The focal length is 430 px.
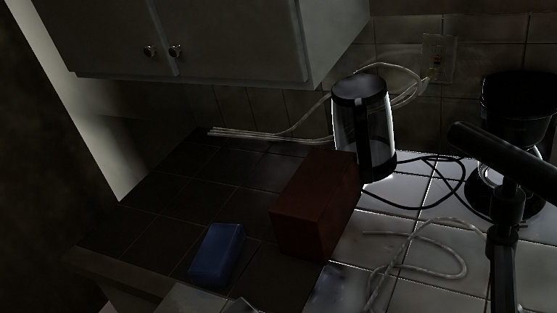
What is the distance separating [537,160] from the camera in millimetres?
408

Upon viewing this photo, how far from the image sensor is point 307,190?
897mm

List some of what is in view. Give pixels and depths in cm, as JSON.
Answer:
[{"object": "brown box", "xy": [298, 222], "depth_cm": 84.5}, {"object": "black power cord", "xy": [422, 159], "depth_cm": 105.5}, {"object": "kettle", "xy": [374, 127], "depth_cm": 98.4}, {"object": "blue block", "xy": [212, 261], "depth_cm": 90.8}]

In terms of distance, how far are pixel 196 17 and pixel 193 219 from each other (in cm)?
53.5

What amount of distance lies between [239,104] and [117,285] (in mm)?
616

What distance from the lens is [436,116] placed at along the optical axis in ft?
3.42

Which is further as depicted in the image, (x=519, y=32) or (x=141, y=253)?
(x=141, y=253)

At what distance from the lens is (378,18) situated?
37.85 inches

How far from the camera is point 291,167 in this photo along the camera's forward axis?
3.890ft

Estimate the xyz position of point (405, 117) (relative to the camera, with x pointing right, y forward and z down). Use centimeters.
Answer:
(31.9, 108.5, -9.8)

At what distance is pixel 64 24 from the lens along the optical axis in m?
0.93

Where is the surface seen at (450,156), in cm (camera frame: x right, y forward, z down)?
(41.8, 105.1, 0.1)

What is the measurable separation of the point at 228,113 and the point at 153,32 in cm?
56.1

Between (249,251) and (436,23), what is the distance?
637mm

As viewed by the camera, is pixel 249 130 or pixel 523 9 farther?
pixel 249 130

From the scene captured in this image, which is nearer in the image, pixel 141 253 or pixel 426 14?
pixel 426 14

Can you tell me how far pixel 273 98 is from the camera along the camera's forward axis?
124.7 cm

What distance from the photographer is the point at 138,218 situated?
114.4 cm
